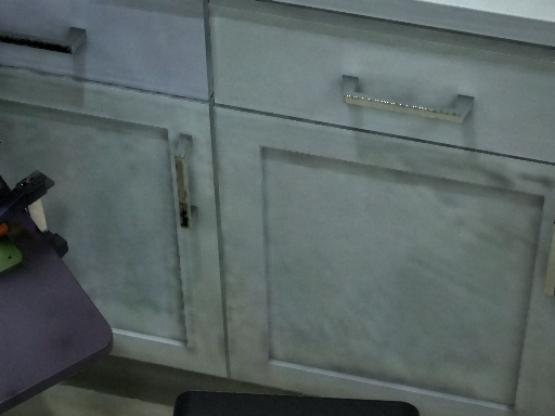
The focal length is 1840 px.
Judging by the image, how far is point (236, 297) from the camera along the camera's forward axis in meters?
2.48

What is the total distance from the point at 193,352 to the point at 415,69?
0.70 meters

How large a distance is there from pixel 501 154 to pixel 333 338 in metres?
0.47

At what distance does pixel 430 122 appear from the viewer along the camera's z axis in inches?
83.78

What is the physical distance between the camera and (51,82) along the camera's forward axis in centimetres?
224.6

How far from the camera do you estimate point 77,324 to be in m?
1.92

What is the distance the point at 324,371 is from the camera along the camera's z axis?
256.9 cm

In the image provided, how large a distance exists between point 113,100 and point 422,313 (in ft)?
1.66

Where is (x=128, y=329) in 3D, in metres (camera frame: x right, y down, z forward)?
(-0.212, 0.174, 2.618)

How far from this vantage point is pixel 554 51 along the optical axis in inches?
79.44

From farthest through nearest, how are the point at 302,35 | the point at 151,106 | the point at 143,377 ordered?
1. the point at 143,377
2. the point at 151,106
3. the point at 302,35

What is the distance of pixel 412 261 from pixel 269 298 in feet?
0.77

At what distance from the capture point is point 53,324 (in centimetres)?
192.1

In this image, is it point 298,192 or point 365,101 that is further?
point 298,192

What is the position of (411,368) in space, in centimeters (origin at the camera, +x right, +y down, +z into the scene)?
(18.3, 22.0, 251.8)

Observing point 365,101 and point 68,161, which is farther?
point 68,161

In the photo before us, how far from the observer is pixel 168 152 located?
230.0 cm
